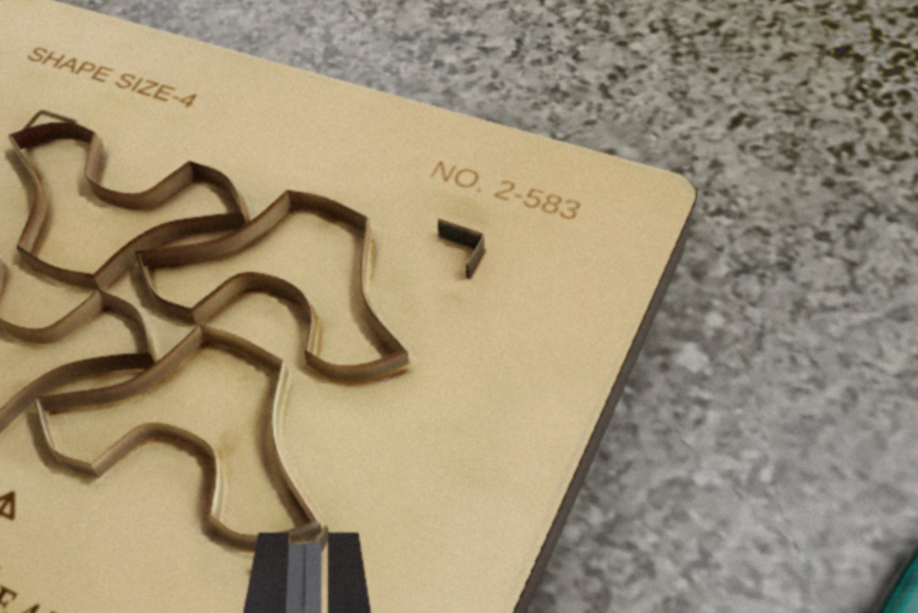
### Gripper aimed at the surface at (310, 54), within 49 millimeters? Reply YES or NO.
YES

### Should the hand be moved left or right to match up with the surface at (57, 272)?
left

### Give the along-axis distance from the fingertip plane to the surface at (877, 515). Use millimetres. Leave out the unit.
75

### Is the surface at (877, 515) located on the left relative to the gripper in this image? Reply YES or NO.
NO

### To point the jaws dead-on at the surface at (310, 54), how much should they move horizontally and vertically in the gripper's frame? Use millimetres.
2 left, then 25 up

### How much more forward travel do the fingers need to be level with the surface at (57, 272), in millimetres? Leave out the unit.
127

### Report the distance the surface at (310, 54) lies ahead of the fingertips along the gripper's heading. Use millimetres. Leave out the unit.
216

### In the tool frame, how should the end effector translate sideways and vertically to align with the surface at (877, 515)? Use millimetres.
119 right, then 41 down

